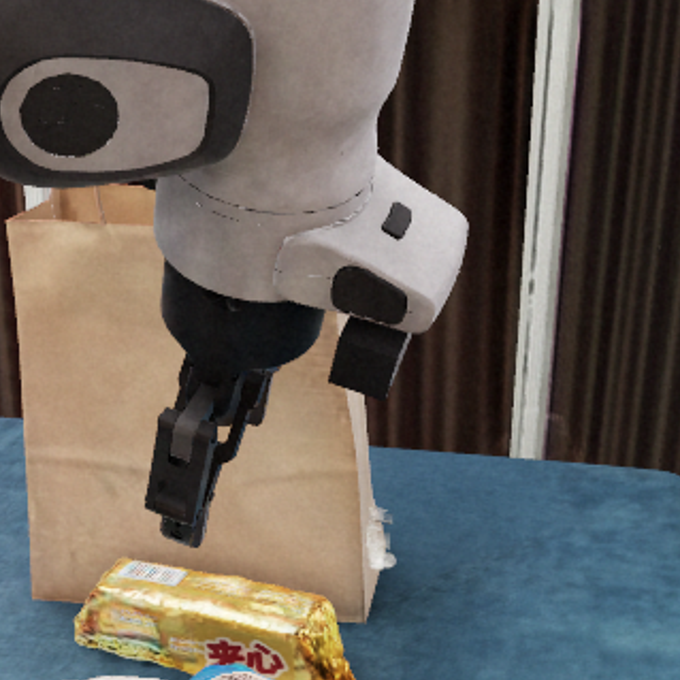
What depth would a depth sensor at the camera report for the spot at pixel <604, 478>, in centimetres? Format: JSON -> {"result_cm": 99.8}
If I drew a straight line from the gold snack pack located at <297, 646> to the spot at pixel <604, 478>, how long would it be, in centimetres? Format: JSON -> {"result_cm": 39.3}
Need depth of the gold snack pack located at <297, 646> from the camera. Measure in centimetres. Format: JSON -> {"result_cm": 68.8}
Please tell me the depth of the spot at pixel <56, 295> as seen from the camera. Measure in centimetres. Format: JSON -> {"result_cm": 73.8}
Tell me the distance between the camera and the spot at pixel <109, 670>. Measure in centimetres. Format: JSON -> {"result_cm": 72.3}
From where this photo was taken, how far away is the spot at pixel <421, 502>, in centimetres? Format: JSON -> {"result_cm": 95.2}
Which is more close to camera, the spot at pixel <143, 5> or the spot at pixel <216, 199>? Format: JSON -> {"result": "spot at pixel <143, 5>"}
